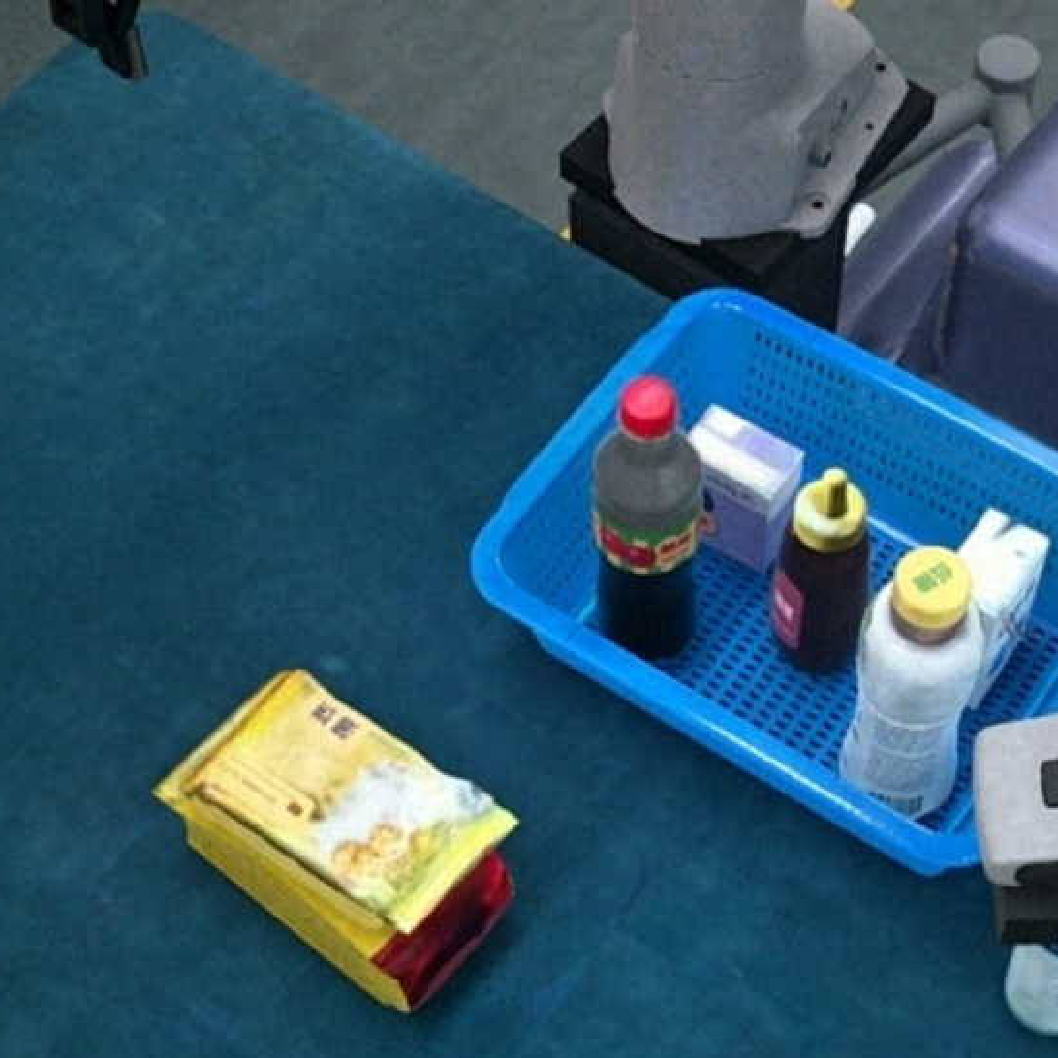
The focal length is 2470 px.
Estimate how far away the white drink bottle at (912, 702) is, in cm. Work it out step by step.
Real span ≈ 5.7 cm
Endpoints: (858, 692), (961, 712)
Apparent span = √((961 - 858)² + (712 - 692)²) = 105 px
Distance from the camera = focal length · real span / apparent span = 2470 · 5.7 / 105 = 134.1 cm
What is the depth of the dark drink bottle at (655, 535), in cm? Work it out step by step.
Real span ≈ 6.0 cm
Endpoints: (594, 535), (701, 535)
Apparent span = 701 - 594 = 107 px
Distance from the camera = focal length · real span / apparent span = 2470 · 6.0 / 107 = 138.5 cm
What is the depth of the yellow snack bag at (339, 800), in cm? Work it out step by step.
Real span ≈ 15.1 cm
Endpoints: (234, 727), (458, 883)
Apparent span = √((458 - 234)² + (883 - 727)²) = 273 px
Distance from the camera = focal length · real span / apparent span = 2470 · 15.1 / 273 = 136.6 cm
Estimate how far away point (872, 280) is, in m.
2.08
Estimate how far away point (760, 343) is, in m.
1.51
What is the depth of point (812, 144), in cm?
162.9
